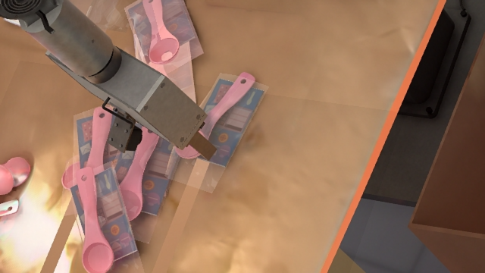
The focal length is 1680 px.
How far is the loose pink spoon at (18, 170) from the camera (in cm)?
193.8
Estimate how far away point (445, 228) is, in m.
2.18
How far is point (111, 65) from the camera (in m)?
1.60
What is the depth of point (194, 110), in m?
1.62
